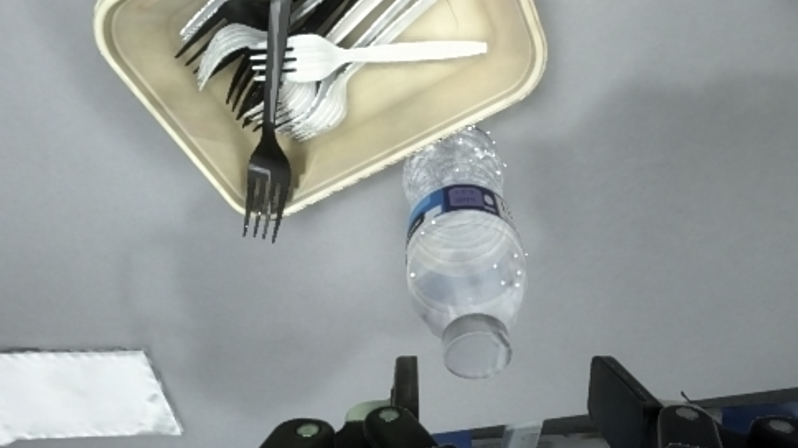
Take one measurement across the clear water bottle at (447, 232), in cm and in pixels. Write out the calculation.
Physical size ≈ 5.7 cm
Endpoints: (406, 238), (515, 224)
Size in pixels = √((515 − 406)² + (238 − 224)²) = 110 px
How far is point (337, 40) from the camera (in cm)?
30.1
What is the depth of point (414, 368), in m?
0.149
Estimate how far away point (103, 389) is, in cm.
50.6
